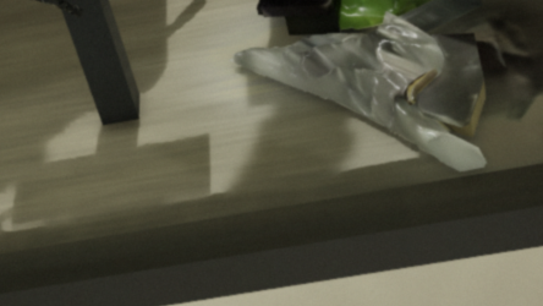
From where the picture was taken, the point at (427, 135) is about 1.48 meters away.
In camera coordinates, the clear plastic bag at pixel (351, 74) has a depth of 1.56 meters.
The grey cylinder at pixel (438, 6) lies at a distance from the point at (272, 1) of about 0.20 meters.
